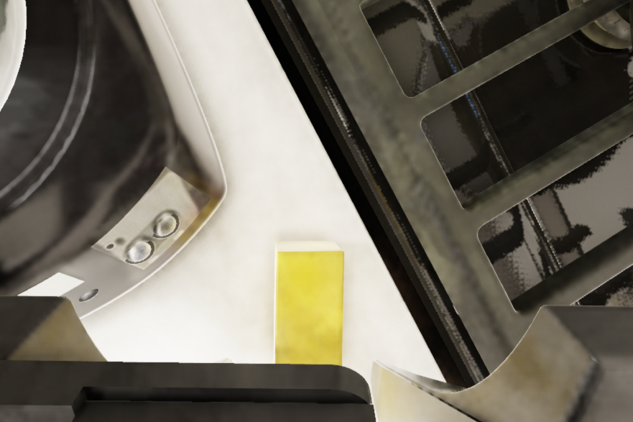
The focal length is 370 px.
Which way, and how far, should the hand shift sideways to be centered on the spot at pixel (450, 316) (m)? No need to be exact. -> right: 0.08
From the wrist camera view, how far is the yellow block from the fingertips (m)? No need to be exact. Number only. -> 0.02
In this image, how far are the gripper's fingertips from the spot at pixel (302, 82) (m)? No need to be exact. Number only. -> 0.15
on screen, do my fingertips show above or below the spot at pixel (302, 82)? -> below
